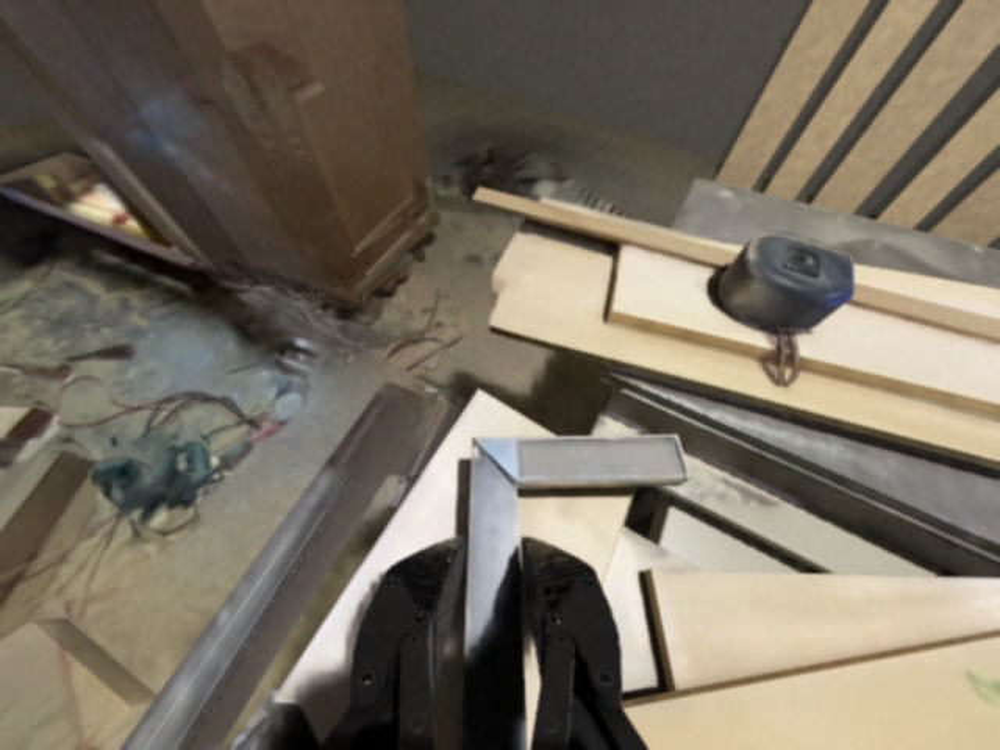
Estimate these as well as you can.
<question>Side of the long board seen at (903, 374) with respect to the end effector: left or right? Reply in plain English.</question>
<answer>Right.</answer>
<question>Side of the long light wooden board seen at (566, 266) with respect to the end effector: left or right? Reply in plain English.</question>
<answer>Right.</answer>
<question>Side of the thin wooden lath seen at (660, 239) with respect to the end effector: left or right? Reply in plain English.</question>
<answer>Right.</answer>
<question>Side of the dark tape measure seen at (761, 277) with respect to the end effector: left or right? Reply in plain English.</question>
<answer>Right.</answer>
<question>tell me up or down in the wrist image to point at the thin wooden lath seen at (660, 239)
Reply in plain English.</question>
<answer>It has to go up to point at the thin wooden lath seen at (660, 239).</answer>
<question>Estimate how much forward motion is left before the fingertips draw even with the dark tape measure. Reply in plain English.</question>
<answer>Close to 8.1cm.</answer>
